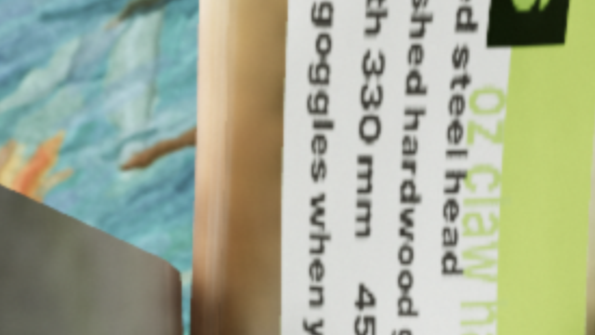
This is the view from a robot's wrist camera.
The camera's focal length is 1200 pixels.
Input: Estimate the distance from the camera to the surface at x=554, y=195. Reply in plain English.
Output: The surface at x=554, y=195 has a depth from the camera of 7.1 cm.
Input: Distance of the surface at x=593, y=221 from the lens? Reply in plain English.
Output: In this image, the depth of the surface at x=593, y=221 is roughly 7.4 cm.
Input: If I drew a straight line from the surface at x=593, y=221 to the surface at x=509, y=119, how long would it be? Reply in plain English.
Output: The surface at x=593, y=221 and the surface at x=509, y=119 sit about 1.0 cm from each other.
Input: How distant is the surface at x=461, y=301 from the surface at x=554, y=195? Reply in plain English.
Output: The segment joining the surface at x=554, y=195 and the surface at x=461, y=301 has a length of 0.8 cm.
Input: Could you work out the distance between the surface at x=544, y=303 and the surface at x=355, y=279? Reply in plain English.
Output: The surface at x=544, y=303 and the surface at x=355, y=279 are 1.1 cm apart.
Input: Depth of the surface at x=444, y=100 from the viewer? Reply in plain English.
Output: The depth at the surface at x=444, y=100 is 6.8 cm.
Input: At what distance from the camera does the surface at x=544, y=303 appear? Reply in plain English.
Output: The surface at x=544, y=303 appears at a camera distance of 7.3 cm.
Input: What's the camera's distance to the surface at x=355, y=279? Reply in plain English.
Output: The depth of the surface at x=355, y=279 is 7.1 cm.
